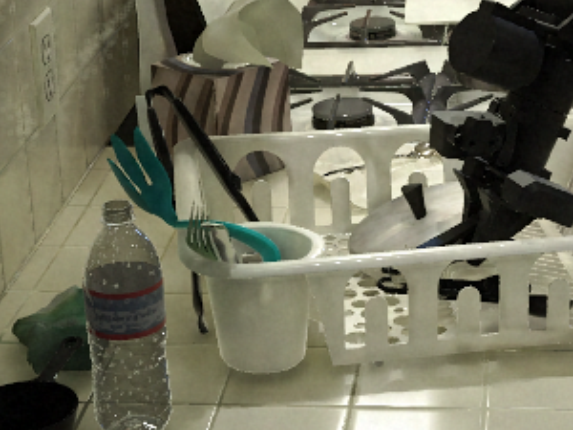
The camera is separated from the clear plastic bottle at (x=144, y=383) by 1.36 metres.
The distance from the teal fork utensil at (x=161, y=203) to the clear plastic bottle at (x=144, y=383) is 0.18 metres.
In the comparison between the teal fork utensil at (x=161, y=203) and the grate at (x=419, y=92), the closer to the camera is the teal fork utensil.
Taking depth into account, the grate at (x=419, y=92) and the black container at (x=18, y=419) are 0.90 metres apart.
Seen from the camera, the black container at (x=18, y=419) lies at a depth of 1.41 metres.
